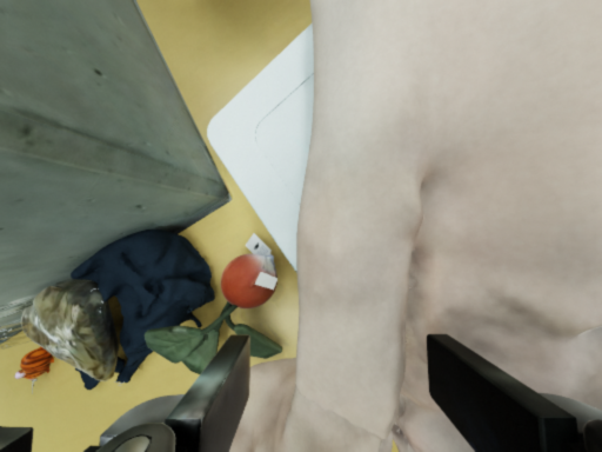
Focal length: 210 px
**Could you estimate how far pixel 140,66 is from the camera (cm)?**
29.8 cm

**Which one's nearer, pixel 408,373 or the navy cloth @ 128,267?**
pixel 408,373

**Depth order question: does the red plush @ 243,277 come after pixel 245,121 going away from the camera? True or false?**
true

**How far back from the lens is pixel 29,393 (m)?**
0.451 m

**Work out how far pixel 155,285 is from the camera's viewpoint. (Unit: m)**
0.301 m

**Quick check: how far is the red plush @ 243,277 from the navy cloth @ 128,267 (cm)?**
18.1 cm

